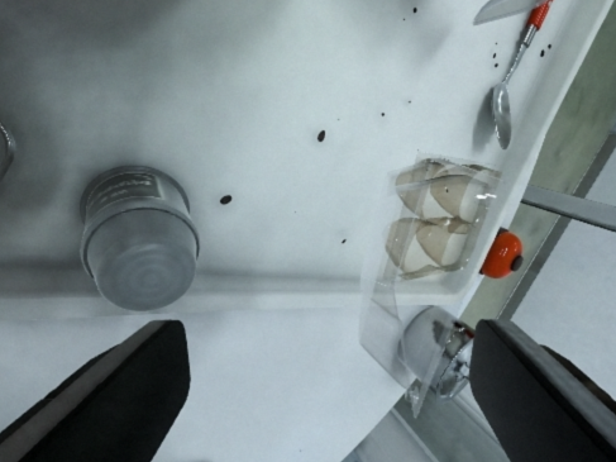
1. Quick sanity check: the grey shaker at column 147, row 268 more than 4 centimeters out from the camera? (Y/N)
Y.
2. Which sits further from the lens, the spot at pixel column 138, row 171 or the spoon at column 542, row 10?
The spoon at column 542, row 10.
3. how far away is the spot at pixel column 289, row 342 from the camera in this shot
26.2 centimeters.
